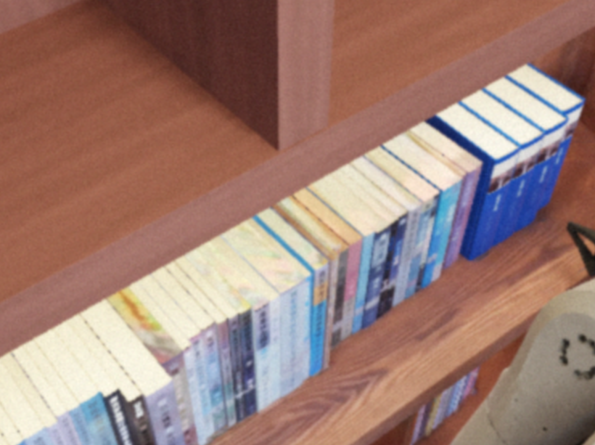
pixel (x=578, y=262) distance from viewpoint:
1303 mm
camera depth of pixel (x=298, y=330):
1032 mm
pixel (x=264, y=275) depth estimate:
970 mm
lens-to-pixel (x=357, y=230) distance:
1058 mm
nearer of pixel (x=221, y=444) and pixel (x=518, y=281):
pixel (x=221, y=444)
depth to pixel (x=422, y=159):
1155 mm
